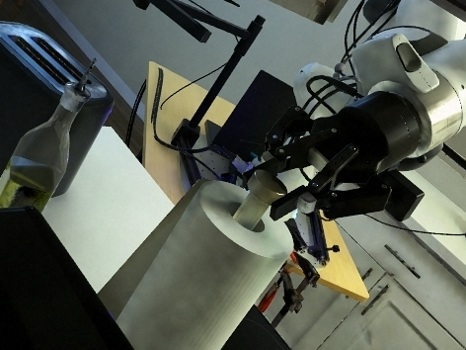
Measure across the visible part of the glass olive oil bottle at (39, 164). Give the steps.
Actual span ≈ 7.0 cm
Edges: (14, 151), (63, 176)
Apparent span = √((63 − 14)² + (176 − 151)²) = 55 px
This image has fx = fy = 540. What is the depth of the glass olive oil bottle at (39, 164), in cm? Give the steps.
Distance from the camera = focal length × actual span / apparent span = 540 × 7.0 / 55 = 68.7 cm
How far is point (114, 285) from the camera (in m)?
0.574
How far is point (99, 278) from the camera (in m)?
0.776
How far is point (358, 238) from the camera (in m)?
1.990
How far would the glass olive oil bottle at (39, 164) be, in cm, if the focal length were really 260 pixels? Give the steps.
Distance from the camera = focal length × actual span / apparent span = 260 × 7.0 / 55 = 33.1 cm
